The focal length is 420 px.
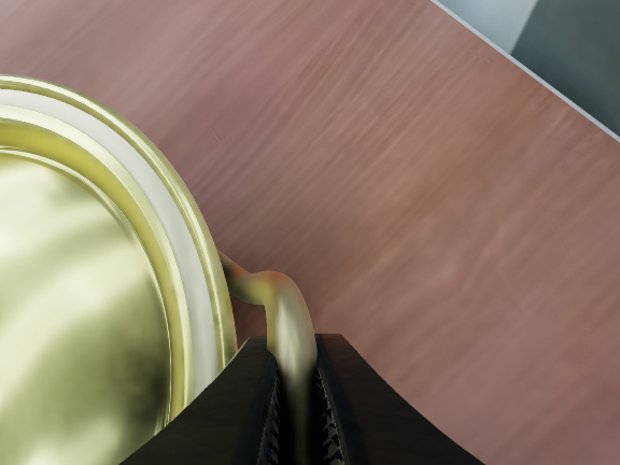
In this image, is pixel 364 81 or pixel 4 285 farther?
pixel 364 81

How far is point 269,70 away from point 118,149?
12.2 cm

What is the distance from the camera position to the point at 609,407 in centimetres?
15.5

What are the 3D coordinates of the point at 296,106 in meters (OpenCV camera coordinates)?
(-0.007, -0.059, 0.199)

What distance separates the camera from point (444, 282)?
173 mm

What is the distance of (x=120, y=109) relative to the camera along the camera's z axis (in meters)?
0.215

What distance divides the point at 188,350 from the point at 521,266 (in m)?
0.136

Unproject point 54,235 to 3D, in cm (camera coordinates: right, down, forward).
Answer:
(-6.3, 0.1, 10.2)

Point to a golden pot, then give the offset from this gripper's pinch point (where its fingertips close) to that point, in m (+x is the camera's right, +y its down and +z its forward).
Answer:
(203, 357), offset (-0.019, 0.000, 0.008)

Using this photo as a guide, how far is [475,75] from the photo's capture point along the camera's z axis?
189 mm

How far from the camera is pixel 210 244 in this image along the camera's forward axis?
0.091 meters

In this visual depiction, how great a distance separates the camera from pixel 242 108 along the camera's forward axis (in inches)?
8.02

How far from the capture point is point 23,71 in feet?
0.757

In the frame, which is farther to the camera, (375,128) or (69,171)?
(375,128)

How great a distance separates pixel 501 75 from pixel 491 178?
47 millimetres

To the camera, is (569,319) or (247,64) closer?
(569,319)

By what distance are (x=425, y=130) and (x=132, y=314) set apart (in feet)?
0.469

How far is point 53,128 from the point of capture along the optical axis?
4.25 inches
